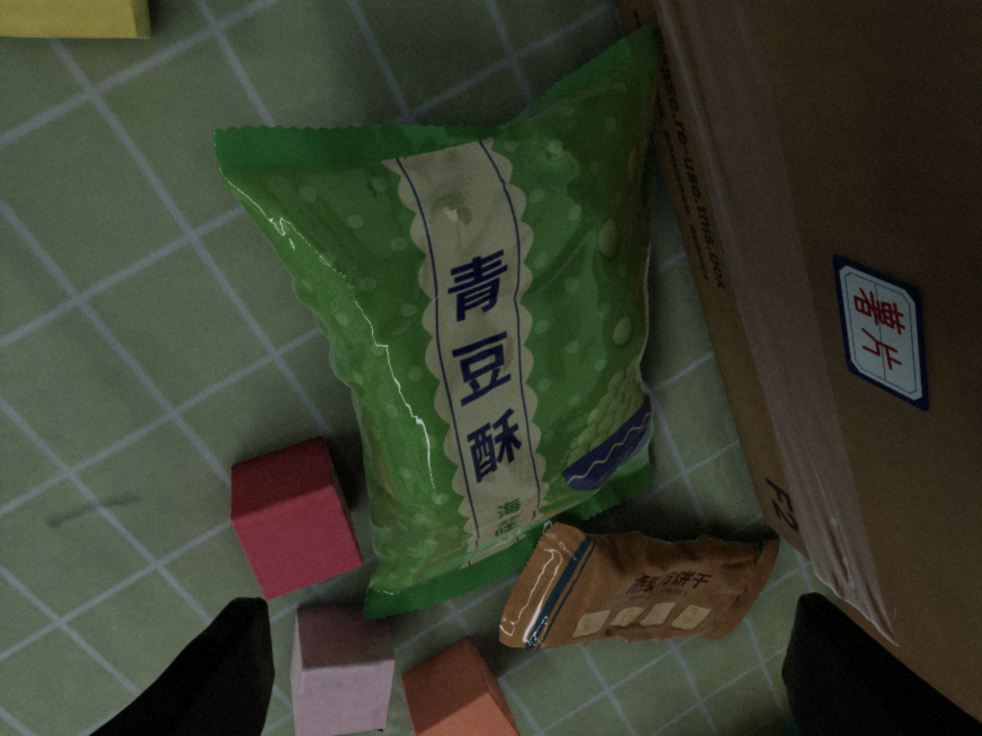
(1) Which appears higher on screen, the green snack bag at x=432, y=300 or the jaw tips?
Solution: The green snack bag at x=432, y=300
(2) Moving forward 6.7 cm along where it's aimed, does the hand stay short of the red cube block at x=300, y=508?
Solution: Yes
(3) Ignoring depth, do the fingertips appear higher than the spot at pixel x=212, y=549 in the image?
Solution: No
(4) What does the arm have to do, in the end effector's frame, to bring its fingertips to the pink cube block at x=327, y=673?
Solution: Left: 6.7 cm, down: 10.5 cm, forward: 9.5 cm
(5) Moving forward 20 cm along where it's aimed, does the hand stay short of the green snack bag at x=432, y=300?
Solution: No
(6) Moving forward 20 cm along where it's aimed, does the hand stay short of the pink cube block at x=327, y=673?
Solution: No
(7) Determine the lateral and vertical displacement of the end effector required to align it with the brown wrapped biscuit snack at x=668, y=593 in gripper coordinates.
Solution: Right: 7.2 cm, down: 11.7 cm
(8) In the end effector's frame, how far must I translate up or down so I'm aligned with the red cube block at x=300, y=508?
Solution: Down: 3.3 cm
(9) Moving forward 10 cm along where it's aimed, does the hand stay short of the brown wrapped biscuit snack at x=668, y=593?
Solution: Yes
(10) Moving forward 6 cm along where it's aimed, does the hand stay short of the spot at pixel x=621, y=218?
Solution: Yes
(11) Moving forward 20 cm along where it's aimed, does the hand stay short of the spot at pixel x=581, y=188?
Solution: No
